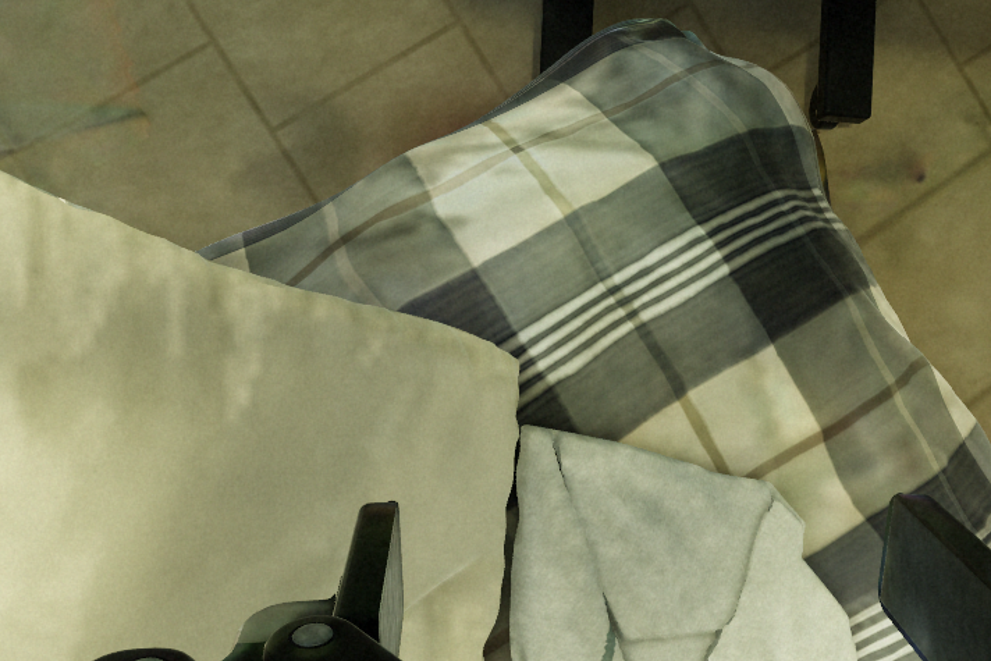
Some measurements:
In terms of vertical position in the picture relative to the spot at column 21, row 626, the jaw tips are further up.
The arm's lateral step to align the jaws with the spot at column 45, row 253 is 0.144 m to the left.
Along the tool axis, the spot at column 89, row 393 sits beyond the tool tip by 0.104 m.
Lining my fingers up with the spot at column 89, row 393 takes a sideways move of 0.139 m to the left.
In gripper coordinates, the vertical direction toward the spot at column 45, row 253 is up.
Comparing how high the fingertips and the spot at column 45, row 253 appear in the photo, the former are lower.
